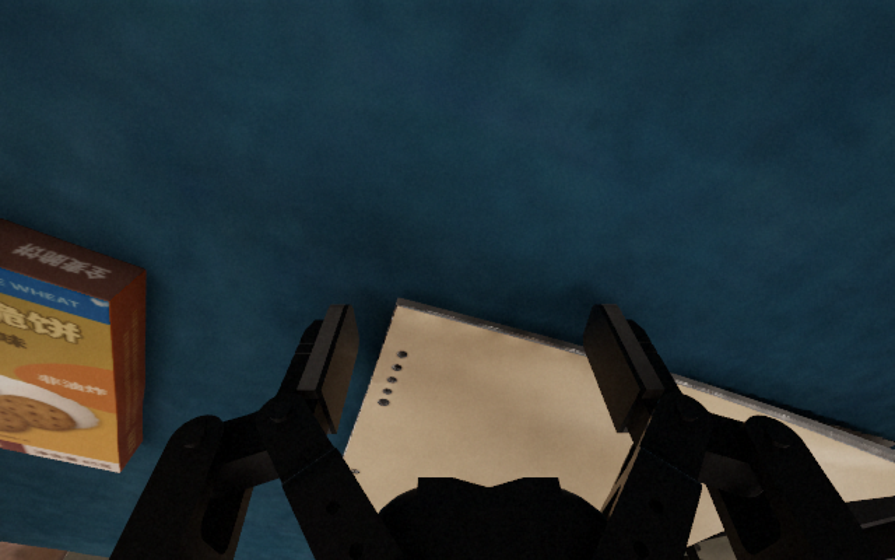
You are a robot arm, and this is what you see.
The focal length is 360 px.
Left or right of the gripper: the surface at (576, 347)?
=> right
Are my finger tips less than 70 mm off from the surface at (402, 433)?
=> Nope.
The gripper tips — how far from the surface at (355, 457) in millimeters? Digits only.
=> 142
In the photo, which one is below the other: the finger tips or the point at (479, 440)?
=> The point at (479, 440).
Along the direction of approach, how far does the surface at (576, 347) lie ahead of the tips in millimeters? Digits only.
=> 7
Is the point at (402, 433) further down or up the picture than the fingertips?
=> Down.
